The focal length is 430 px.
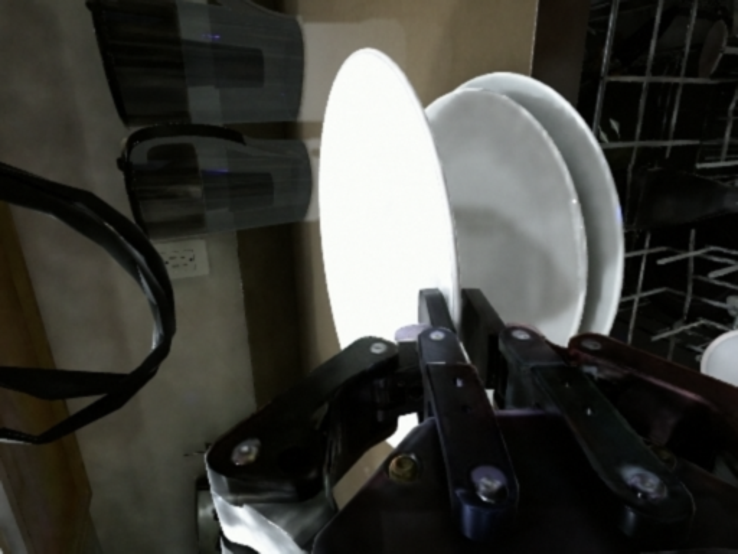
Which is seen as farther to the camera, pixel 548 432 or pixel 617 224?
pixel 617 224

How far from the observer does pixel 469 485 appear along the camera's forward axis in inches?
2.76

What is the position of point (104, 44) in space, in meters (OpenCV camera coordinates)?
(-0.316, -0.278, 0.511)

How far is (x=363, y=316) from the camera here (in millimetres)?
281

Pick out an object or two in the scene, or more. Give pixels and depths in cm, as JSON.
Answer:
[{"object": "dishwasher rack", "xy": [676, 196], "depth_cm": 44.2}, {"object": "water pitcher", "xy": [178, 159], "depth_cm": 58.5}]

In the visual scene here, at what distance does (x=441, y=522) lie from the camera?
7.1 cm

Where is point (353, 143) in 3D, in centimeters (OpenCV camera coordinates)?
(-0.9, -7.8, 25.0)

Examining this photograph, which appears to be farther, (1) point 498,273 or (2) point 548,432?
(1) point 498,273

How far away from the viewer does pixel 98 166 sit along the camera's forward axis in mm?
703

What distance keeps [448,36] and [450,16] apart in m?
0.012

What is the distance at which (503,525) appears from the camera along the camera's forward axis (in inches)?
2.63

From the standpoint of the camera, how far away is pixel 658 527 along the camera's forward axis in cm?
6.5

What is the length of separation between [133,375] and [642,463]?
9.5 cm

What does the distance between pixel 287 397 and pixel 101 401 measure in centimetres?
3.7

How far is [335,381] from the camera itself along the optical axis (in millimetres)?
104

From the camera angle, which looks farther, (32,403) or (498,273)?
(32,403)

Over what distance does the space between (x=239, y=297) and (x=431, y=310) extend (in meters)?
0.773

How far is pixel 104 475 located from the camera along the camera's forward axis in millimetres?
861
